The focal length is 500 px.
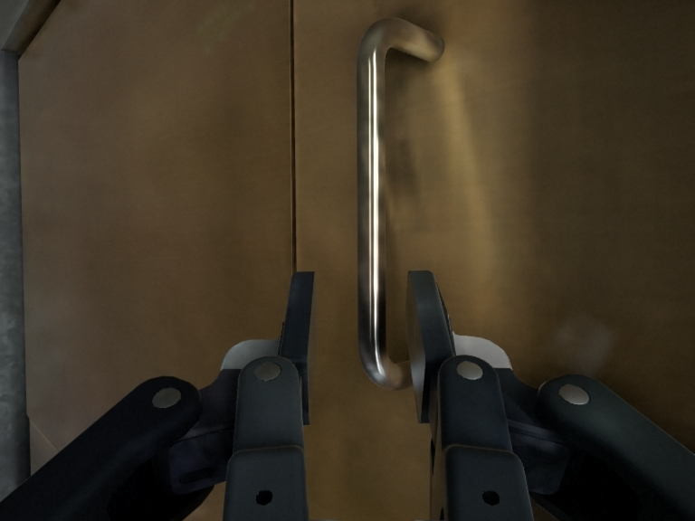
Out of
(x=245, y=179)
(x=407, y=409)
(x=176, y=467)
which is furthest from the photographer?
(x=245, y=179)

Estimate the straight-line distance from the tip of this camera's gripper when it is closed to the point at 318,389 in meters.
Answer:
0.08

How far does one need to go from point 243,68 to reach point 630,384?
0.694 feet

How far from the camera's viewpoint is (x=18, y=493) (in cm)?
7.6

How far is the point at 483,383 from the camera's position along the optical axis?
0.10m

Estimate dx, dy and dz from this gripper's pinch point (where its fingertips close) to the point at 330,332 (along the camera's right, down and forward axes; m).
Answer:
(-0.011, 0.017, 0.055)

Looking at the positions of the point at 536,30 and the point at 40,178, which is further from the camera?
the point at 40,178

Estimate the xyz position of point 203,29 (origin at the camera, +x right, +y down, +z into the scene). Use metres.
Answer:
(-0.079, -0.127, 0.273)

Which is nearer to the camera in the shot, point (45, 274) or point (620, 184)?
point (620, 184)

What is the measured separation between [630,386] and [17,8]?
66.1 centimetres

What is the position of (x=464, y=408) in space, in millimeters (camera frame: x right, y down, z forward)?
(21, 27, 91)

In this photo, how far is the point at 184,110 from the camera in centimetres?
29.2

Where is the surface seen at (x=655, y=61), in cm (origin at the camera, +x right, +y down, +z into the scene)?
(7.0, -4.5, 11.3)

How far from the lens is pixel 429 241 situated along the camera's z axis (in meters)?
0.16

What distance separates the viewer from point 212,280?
27.2 cm

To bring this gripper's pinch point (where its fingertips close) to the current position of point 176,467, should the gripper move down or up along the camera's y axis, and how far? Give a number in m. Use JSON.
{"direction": "down", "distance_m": 0.028}

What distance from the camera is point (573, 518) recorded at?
9.6cm

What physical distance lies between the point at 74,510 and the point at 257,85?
0.20 meters

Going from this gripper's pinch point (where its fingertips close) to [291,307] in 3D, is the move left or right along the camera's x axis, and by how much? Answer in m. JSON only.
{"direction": "left", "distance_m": 0.018}

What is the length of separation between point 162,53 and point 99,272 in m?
0.20

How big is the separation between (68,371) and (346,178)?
0.43 metres

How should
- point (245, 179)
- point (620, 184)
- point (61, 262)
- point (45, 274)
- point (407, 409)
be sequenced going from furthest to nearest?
point (45, 274) > point (61, 262) > point (245, 179) > point (407, 409) > point (620, 184)

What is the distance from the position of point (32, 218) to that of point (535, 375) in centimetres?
63.4

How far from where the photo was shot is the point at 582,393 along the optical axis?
0.306 ft

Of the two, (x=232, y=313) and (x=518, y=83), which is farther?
(x=232, y=313)

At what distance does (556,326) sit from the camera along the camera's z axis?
0.13m

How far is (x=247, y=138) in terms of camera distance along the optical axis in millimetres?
242
